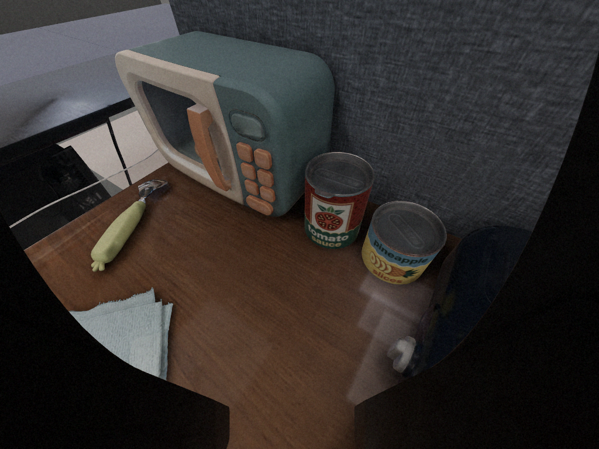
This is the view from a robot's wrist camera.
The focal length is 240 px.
The tomato sauce can at (340, 221) - up or down from the gripper axis in the wrist image? Up
to reach the surface at (226, 130) the gripper should move how much each direction in its frame 2.7 inches left; 6.2 inches up; 5.9 inches forward
With a tolerance of 2 inches, is the gripper pointed at the surface at (193, 325)? No
Where is the tomato sauce can at (340, 221) left-right relative to the gripper fingers, and how far? 1.7 inches right
Does the surface at (418, 326) lie on the left-hand or right-hand side of the gripper? Right
